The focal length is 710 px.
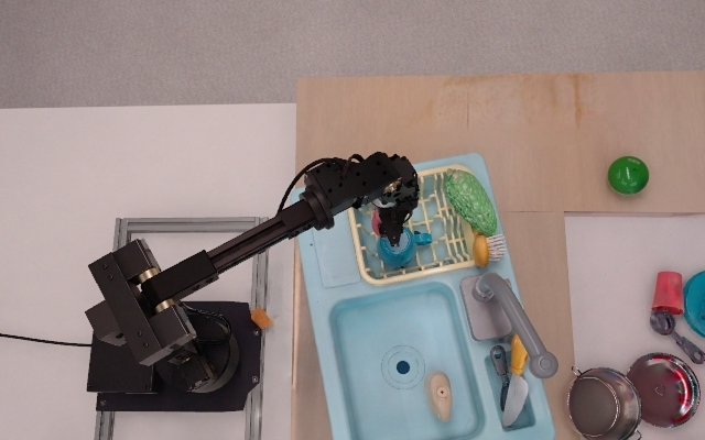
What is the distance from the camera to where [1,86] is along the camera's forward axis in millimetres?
2021

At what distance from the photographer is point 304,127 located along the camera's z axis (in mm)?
1116

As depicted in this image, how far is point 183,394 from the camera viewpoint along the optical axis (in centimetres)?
100.5

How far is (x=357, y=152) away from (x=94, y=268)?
1.744 feet

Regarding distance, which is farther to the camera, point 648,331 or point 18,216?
point 18,216

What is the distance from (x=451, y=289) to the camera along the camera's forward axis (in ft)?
3.046

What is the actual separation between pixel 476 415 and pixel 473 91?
493 mm

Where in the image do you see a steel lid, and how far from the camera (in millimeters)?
[669,404], 971 millimeters

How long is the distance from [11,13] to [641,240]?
187.4 cm

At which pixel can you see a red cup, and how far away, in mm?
(663,294), 986 mm

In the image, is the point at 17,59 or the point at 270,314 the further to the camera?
the point at 17,59

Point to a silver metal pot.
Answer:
[609, 402]

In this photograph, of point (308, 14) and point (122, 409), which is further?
point (308, 14)

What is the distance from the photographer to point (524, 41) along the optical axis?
6.408 ft

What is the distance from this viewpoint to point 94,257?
1.091m

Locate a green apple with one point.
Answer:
(635, 177)

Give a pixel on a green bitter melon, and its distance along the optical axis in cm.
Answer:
(480, 213), 90.5 cm

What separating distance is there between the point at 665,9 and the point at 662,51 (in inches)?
5.06

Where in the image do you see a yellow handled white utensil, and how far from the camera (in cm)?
(511, 413), 89.9 cm

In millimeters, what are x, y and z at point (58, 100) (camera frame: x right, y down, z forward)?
(-826, -336, 1998)

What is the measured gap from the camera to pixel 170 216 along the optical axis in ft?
3.610

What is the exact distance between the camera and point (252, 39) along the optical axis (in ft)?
6.591

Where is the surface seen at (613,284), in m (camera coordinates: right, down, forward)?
(0.378, 0.093, 1.030)
